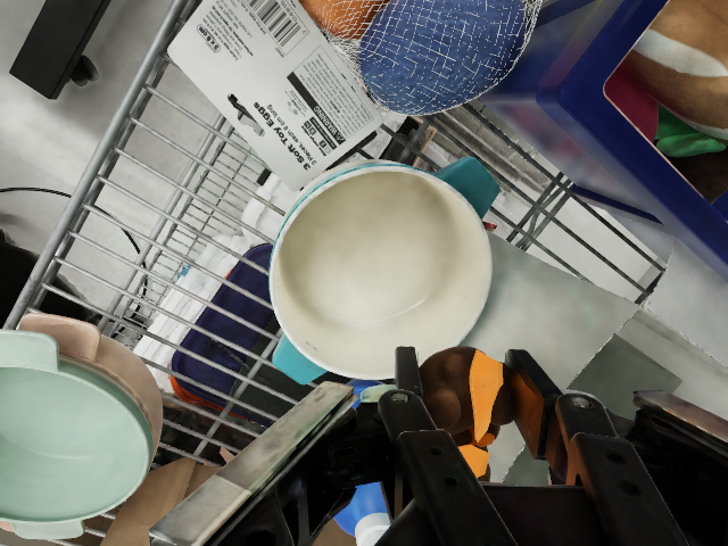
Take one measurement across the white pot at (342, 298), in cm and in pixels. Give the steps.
Physical size ≈ 12.5 cm
Edges: (268, 274), (492, 266)
Size in pixels = √((492 - 268)² + (274 - 266)²) = 224 px
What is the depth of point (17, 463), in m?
0.268
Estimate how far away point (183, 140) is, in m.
0.923
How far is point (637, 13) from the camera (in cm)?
13.3
